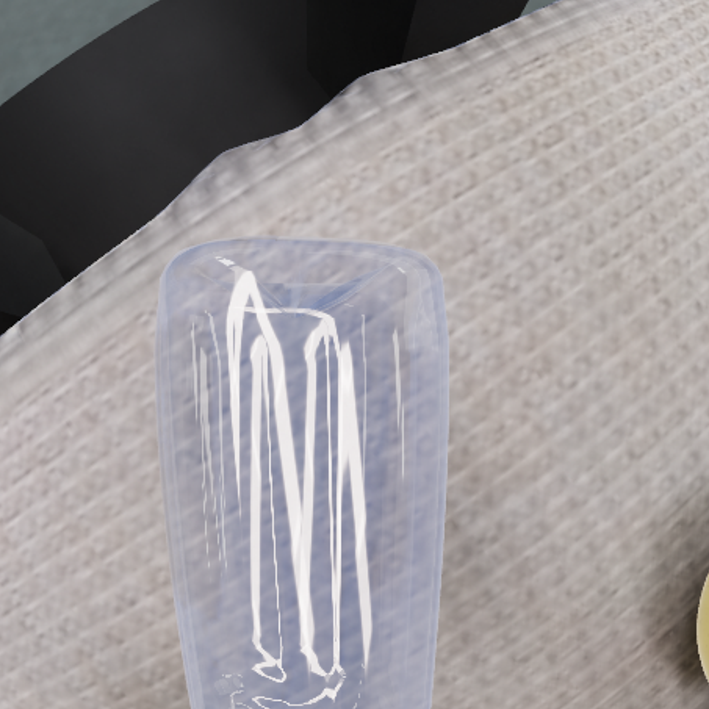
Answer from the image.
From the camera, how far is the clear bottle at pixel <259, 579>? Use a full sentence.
The clear bottle at pixel <259, 579> sits 92 mm from the camera.

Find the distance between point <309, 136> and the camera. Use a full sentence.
From the viewpoint of this photo, point <309, 136> is 161 mm away.

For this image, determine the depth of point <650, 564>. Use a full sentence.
In camera coordinates, point <650, 564> has a depth of 158 mm.

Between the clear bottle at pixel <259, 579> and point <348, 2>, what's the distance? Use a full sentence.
Measured point to point, the clear bottle at pixel <259, 579> and point <348, 2> are 474 mm apart.

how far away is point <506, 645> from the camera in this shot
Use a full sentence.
Seen from the camera, point <506, 645> lies at a depth of 152 mm.

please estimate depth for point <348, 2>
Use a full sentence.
From the lens, point <348, 2> is about 429 mm away.

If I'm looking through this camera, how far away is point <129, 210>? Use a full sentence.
Relative to the camera, point <129, 210> sits at a depth of 729 mm.

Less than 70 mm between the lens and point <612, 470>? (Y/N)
N

